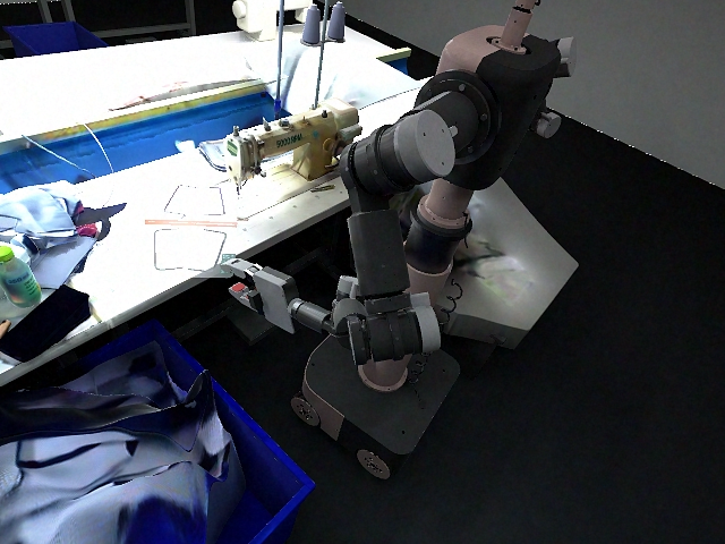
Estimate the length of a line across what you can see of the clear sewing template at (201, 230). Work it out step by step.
Actual span ≈ 25.6 cm
Endpoints: (143, 227), (235, 232)
Apparent span = √((235 - 143)² + (232 - 227)²) = 92 px
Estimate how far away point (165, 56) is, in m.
2.031
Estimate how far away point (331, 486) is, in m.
1.549
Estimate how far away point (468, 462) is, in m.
1.705
